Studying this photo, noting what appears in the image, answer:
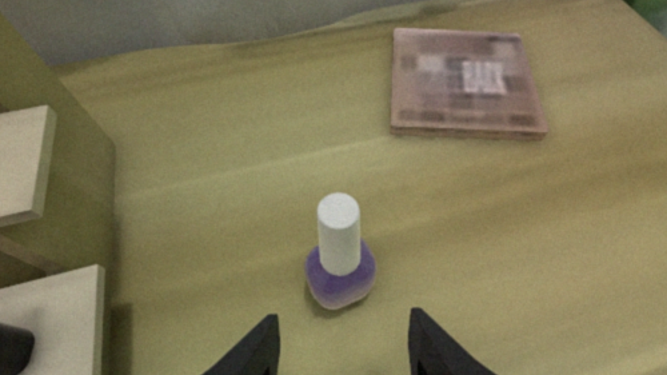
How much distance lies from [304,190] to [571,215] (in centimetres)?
15.6

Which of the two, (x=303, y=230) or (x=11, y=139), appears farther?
(x=303, y=230)

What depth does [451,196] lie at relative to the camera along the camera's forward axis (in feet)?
0.688

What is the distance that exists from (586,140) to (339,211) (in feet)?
0.665

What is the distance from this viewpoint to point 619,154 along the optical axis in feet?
0.731

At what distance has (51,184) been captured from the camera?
0.164 m

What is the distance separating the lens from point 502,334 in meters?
0.167

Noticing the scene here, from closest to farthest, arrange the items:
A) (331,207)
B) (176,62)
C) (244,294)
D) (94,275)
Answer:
(331,207) → (94,275) → (244,294) → (176,62)

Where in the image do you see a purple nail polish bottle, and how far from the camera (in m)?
(351, 287), 0.153 m

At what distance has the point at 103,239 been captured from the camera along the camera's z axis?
0.631ft

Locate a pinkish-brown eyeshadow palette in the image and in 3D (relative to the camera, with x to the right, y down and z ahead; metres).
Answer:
(499, 87), at (0.115, -0.068, 0.244)

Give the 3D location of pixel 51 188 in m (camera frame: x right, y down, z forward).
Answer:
(-0.123, 0.001, 0.163)

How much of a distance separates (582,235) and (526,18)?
0.664ft

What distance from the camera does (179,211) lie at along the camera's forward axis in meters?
0.211

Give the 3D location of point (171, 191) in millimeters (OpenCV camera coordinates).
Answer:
(-96, 3, 218)

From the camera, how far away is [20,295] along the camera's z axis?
14.5 centimetres

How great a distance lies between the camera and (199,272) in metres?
0.190

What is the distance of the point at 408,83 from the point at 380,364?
17.9 cm
